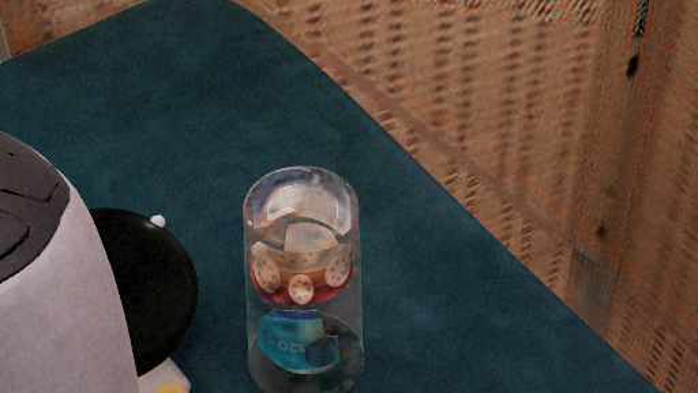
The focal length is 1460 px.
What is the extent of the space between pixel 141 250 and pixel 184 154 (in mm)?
168

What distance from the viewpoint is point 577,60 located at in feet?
3.889

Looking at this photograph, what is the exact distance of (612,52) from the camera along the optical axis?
119.1 centimetres

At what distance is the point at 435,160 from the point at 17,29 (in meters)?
0.395

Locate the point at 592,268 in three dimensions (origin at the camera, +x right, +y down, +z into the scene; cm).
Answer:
(23.2, 6.8, 139.3)

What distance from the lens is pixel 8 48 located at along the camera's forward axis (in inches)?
36.97

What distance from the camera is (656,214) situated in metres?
1.282

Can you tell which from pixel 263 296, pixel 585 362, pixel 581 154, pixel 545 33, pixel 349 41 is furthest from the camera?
pixel 581 154

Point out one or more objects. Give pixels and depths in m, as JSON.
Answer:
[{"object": "clear plastic jar", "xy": [319, 232], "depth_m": 0.666}]

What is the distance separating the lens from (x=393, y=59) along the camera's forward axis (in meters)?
1.095

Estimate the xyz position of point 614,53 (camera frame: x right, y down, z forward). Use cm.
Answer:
(21.6, -11.6, 119.3)

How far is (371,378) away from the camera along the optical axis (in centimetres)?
74.4

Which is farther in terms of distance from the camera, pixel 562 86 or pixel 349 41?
pixel 562 86

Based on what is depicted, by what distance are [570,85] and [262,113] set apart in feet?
1.313

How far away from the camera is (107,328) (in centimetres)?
35.0

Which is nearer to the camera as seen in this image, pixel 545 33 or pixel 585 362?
pixel 585 362

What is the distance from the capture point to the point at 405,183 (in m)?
0.840

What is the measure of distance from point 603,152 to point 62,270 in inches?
39.07
